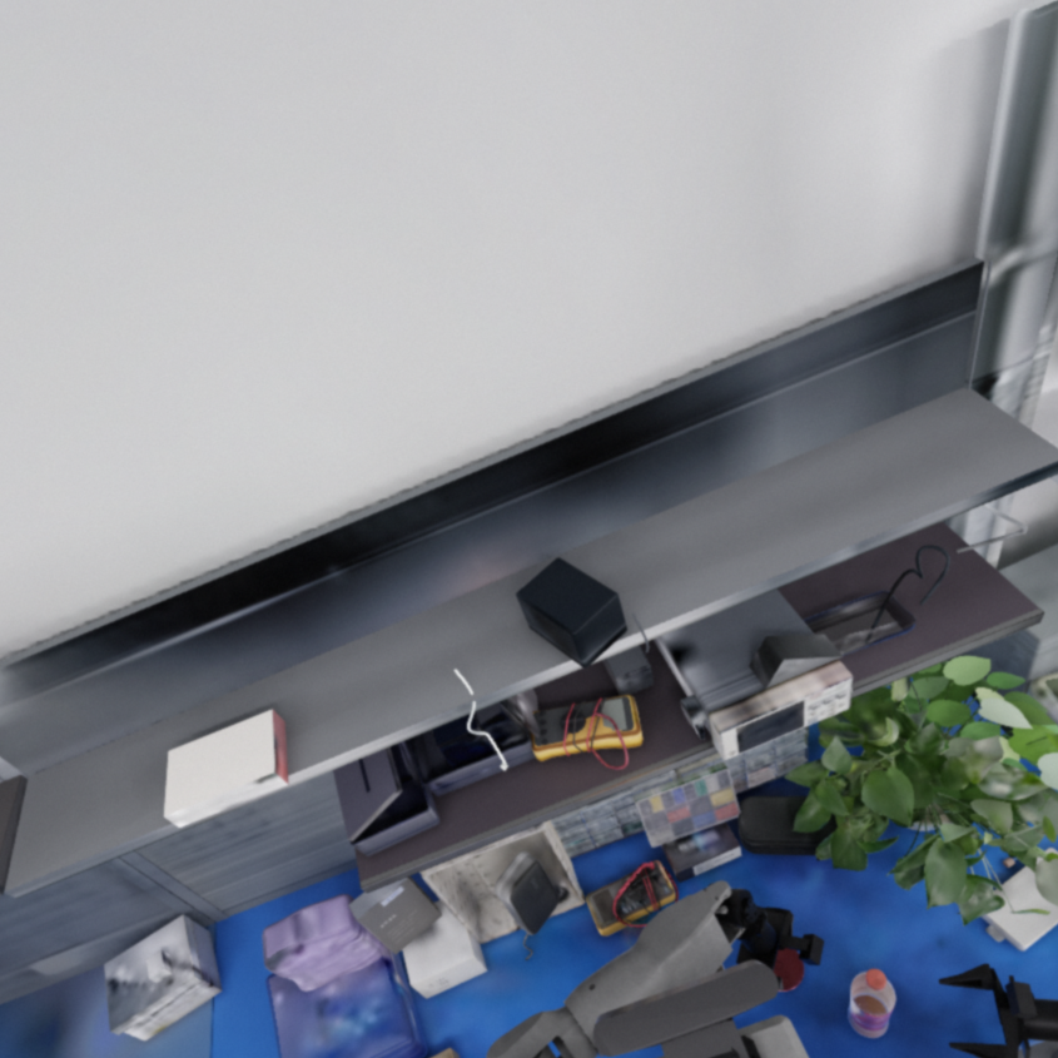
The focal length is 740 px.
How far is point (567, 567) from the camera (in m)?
1.12
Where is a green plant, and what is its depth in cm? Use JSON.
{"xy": [973, 785], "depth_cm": 128.4}
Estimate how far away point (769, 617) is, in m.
1.21
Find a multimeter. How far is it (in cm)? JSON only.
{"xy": [579, 729], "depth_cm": 124.0}
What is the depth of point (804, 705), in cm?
111.9
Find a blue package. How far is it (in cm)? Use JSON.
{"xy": [361, 1014], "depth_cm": 145.1}
